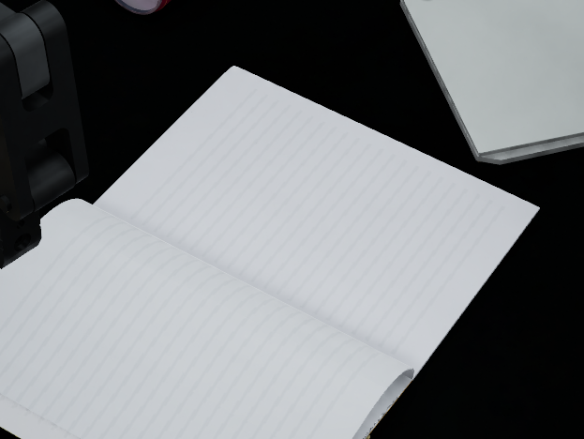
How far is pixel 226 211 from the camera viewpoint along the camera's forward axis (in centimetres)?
97.3

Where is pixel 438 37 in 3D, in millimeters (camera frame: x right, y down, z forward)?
(90, -112, 1071)

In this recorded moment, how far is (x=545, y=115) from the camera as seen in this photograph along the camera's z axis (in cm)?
102.9

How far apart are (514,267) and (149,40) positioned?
27.5 cm

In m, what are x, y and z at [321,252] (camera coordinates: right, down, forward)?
(0.017, 0.018, 0.956)

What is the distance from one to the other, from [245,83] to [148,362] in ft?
0.775

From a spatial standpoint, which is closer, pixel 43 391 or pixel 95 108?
pixel 43 391

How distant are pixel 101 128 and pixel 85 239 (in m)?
0.120

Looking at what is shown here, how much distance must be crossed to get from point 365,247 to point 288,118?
108mm

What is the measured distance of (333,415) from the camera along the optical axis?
0.848 meters

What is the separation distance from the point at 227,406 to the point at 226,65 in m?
0.277

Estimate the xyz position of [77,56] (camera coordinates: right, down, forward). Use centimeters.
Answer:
(-13.1, -9.9, 105.7)

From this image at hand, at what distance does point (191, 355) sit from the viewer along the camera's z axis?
870 mm

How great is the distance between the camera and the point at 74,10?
108.5 cm

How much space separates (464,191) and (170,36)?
0.216 metres

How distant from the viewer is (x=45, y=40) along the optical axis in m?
0.441

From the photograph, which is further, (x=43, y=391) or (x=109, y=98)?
(x=109, y=98)

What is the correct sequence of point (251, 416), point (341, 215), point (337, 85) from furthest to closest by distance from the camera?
1. point (337, 85)
2. point (341, 215)
3. point (251, 416)

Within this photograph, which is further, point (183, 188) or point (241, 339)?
point (183, 188)

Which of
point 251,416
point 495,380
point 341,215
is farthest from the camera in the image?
point 341,215

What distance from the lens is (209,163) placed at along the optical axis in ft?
3.272

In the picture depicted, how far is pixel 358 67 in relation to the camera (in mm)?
1063

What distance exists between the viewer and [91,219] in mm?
928
